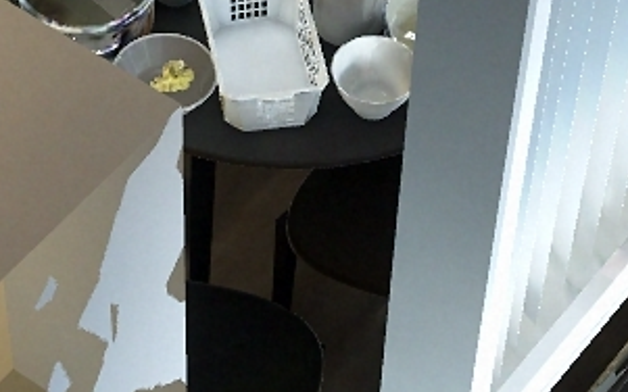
Q: Give me the direct distance from the white plastic basket located at column 255, row 82 to the white bowl located at column 370, row 61. Measure in feet.
A: 0.7 ft
Q: I need to know which of the spot at column 82, row 388 and the spot at column 201, row 305 is farther from the camera.
A: The spot at column 201, row 305
Q: Estimate the camera's range to the white plastic basket located at column 255, row 82. Measure in feet.
A: 14.5 ft
Q: Estimate the distance that separates the spot at column 201, row 305 and the spot at column 82, row 388. Measure in feet.
A: 4.2 ft
Q: What's the distance to the white bowl located at column 370, row 61 from the camera position? Measure in feet.
A: 14.4 ft
Q: The spot at column 232, row 359 — depth? Measure in feet.
A: 14.4 ft
